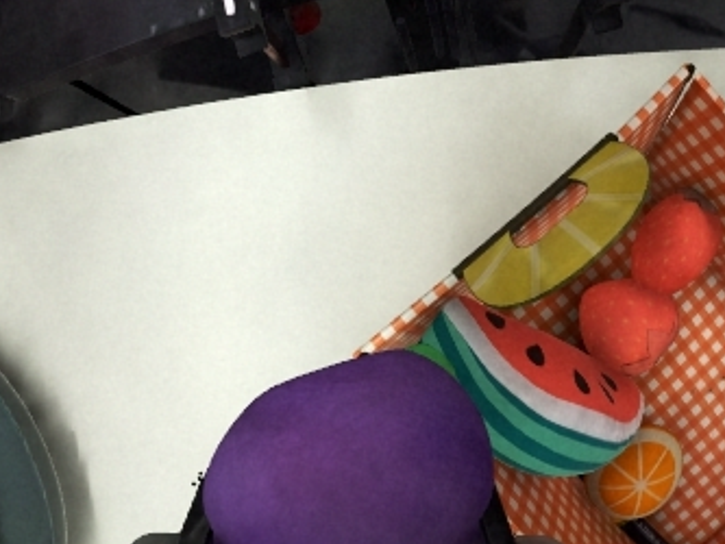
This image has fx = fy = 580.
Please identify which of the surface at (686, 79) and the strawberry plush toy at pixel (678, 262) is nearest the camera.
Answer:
The surface at (686, 79).
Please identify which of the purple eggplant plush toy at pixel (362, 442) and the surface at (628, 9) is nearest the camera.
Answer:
The purple eggplant plush toy at pixel (362, 442).
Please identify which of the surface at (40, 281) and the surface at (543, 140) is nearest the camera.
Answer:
The surface at (543, 140).
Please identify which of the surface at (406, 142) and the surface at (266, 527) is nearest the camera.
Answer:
The surface at (266, 527).
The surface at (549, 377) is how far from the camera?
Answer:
218 mm.
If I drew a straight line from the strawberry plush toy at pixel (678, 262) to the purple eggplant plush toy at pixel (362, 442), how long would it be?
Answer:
190 mm.
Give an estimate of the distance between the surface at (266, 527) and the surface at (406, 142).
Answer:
244 mm.
